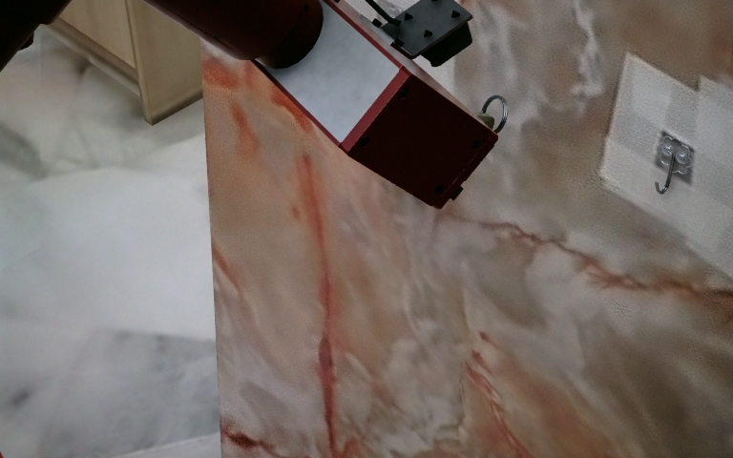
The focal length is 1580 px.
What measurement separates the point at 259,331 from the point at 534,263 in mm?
369

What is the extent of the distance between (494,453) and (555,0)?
1.261ft

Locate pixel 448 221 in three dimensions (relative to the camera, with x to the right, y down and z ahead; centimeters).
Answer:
(5.6, -0.5, 107.8)

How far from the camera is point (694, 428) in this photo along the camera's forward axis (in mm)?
987

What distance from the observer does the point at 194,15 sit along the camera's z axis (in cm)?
62.7

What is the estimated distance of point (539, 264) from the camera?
1027 millimetres

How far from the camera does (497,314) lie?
3.551 feet

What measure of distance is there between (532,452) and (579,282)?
0.566 ft

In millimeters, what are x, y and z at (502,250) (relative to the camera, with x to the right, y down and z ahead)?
(90, 14, 1049)

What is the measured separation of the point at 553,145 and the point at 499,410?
0.24 meters

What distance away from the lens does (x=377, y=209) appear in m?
1.13

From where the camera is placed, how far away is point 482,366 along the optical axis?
1122 mm

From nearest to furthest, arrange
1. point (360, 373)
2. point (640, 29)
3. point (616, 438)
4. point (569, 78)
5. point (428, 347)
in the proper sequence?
point (640, 29)
point (569, 78)
point (616, 438)
point (428, 347)
point (360, 373)

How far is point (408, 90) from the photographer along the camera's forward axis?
0.64m

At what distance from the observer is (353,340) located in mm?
1231

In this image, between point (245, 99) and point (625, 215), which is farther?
point (245, 99)

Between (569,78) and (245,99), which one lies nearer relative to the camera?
(569,78)
